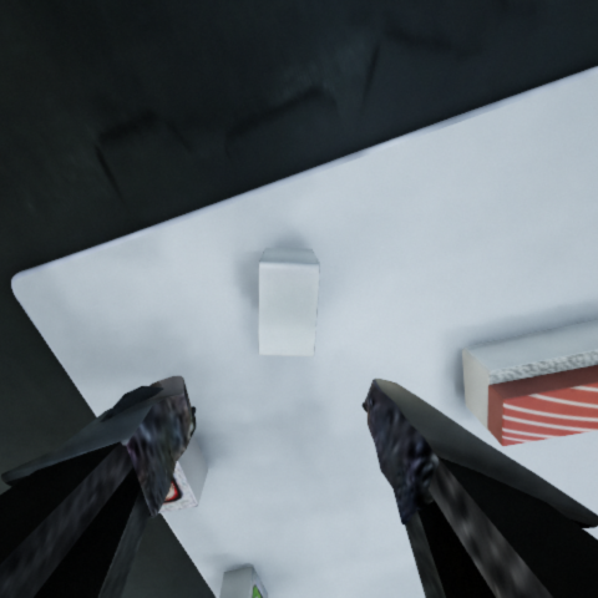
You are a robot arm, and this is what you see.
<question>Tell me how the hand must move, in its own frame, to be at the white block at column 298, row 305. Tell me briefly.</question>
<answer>6 millimeters right, 18 millimeters up and 23 millimeters forward in the hand's frame.</answer>
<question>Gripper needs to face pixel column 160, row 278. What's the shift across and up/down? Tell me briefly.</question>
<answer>Shift 57 millimeters left and 16 millimeters up.</answer>
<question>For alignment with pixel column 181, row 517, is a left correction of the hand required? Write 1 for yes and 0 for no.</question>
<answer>1</answer>
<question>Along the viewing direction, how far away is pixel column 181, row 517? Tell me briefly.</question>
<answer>193 millimeters from the camera.</answer>
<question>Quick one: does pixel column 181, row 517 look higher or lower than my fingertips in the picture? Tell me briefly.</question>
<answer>Pixel column 181, row 517 is lower in the picture.</answer>
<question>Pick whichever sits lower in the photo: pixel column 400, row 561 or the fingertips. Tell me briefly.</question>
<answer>Pixel column 400, row 561 is lower in the photo.</answer>
